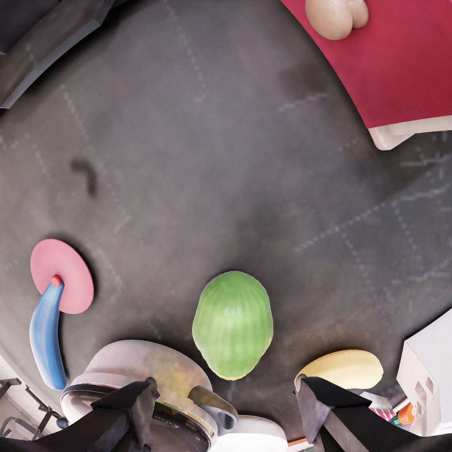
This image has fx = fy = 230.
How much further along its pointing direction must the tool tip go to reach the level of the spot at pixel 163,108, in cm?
3.8 cm
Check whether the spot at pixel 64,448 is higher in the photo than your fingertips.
no
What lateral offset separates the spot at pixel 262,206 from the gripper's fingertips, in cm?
right by 2.1 cm
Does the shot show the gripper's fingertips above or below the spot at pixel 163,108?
below
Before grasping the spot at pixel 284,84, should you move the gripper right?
yes
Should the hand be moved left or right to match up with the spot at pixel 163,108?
left
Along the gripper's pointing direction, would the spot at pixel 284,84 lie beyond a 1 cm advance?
yes
